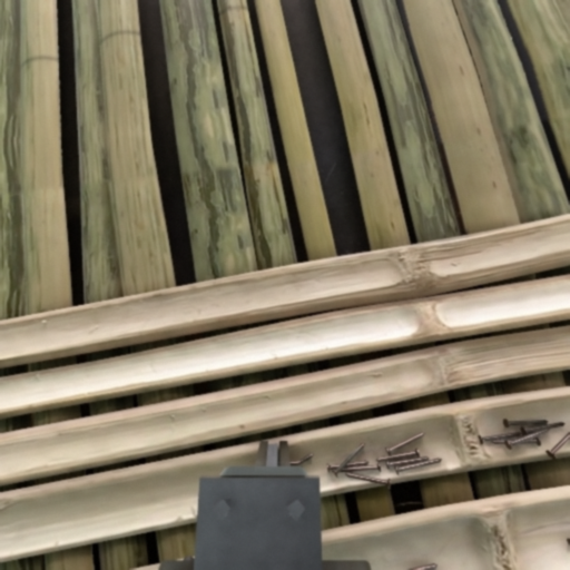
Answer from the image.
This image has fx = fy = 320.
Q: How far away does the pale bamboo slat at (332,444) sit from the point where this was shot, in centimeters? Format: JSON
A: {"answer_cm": 17}
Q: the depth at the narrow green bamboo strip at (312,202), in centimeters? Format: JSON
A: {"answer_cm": 20}
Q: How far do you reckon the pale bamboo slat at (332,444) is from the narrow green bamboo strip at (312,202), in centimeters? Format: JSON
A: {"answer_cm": 14}
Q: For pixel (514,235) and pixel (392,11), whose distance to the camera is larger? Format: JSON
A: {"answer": "pixel (392,11)"}
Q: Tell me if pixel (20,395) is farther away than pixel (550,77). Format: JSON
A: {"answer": false}
